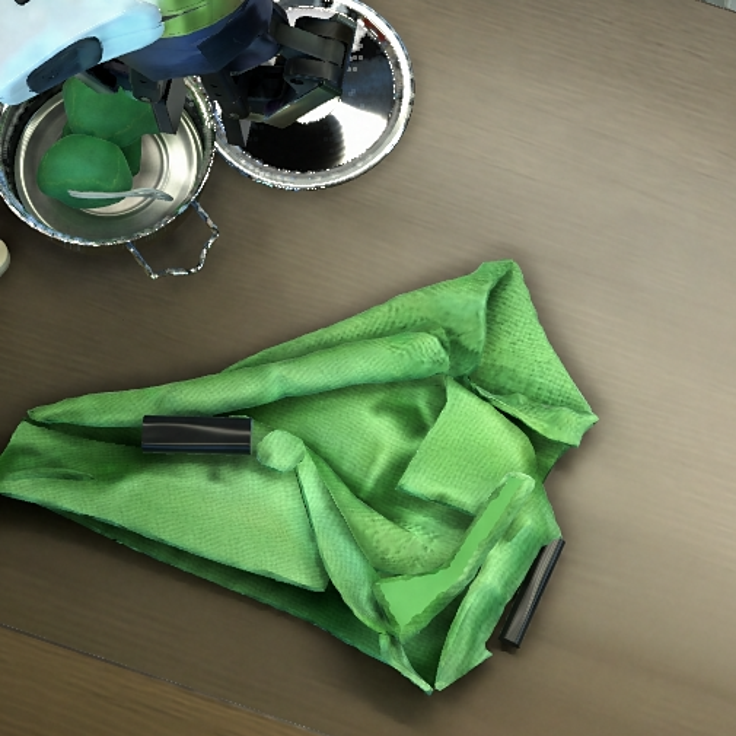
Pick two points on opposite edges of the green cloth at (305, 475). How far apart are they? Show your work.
Actual size ≈ 14.1 cm
Endpoints: (265, 350), (363, 652)
Size in the image = √((363 - 265)² + (652 - 350)²) = 318 px
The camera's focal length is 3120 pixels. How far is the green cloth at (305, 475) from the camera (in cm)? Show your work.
Depth = focal length · actual size / size in the image = 3120 · 14.1 / 318 = 138.3 cm
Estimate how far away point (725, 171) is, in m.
1.389
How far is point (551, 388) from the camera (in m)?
1.342
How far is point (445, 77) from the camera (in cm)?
140.1
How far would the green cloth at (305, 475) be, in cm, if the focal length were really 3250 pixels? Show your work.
Depth = focal length · actual size / size in the image = 3250 · 14.1 / 318 = 144.1 cm
